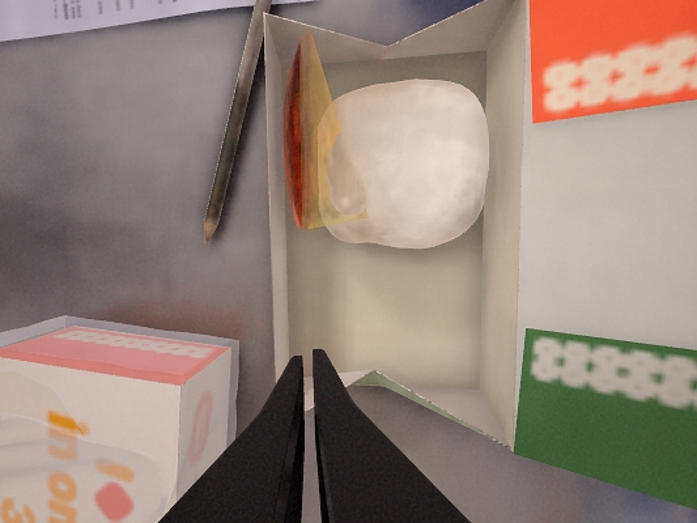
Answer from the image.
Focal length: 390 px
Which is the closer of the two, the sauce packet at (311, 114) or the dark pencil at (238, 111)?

The sauce packet

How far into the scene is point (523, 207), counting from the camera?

~14.5 cm

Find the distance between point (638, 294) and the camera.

~13.0 cm

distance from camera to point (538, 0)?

~13.7 cm

